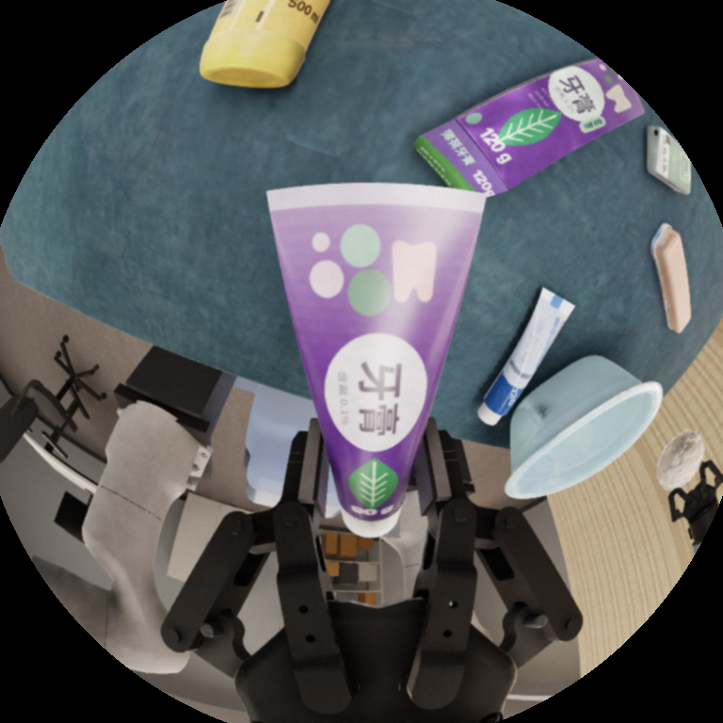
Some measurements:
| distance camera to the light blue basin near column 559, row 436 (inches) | 7.8 |
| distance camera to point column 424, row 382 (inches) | 2.8 |
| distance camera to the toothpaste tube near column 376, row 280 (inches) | 2.3 |
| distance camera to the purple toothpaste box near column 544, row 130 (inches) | 3.6 |
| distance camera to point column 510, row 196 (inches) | 6.0 |
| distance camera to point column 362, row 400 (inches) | 2.8 |
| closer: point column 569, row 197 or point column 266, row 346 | point column 569, row 197 |
